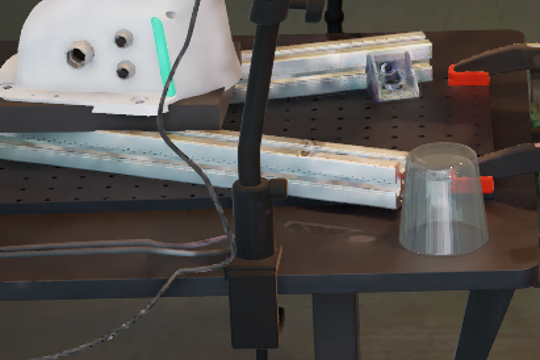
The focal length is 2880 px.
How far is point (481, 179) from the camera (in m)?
2.530
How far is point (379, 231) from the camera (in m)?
2.479
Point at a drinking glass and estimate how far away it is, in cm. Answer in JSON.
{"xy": [443, 195], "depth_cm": 241.5}
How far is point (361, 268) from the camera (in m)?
2.408
